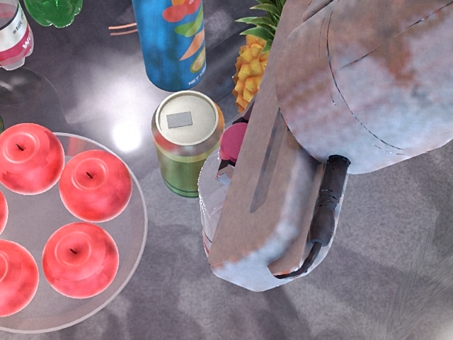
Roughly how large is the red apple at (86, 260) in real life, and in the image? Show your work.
True size: about 6.8 cm
Edges: (41, 260), (118, 260)
Apparent size = 118 - 41 = 77 px
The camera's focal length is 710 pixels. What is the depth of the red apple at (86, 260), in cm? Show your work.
Depth = focal length * true size / apparent size = 710 * 6.8 / 77 = 62.7 cm
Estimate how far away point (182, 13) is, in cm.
66.4
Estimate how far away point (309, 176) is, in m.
0.362
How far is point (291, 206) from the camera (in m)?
0.352
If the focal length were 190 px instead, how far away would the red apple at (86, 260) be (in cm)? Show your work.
Depth = focal length * true size / apparent size = 190 * 6.8 / 77 = 16.8 cm
